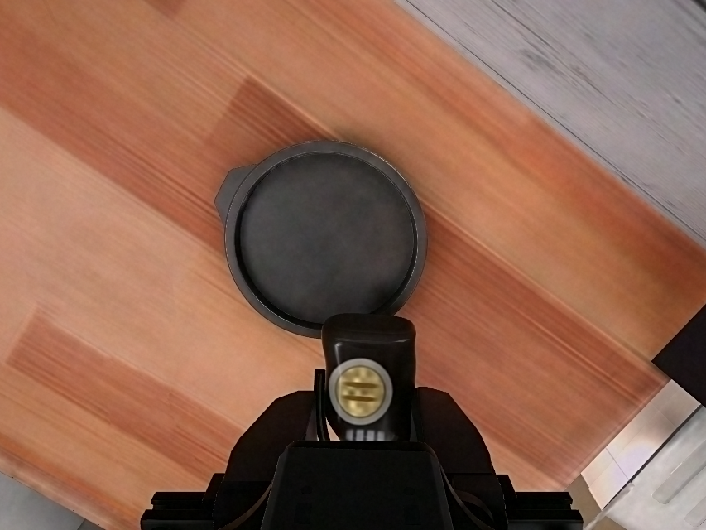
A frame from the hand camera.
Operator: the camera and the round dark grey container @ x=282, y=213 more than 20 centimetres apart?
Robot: No
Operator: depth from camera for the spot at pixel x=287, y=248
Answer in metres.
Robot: 0.176
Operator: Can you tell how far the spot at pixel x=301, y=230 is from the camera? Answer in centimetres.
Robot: 17.4
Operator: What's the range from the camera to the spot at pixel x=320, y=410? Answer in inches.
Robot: 6.3
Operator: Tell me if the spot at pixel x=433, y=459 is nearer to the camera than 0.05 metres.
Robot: No
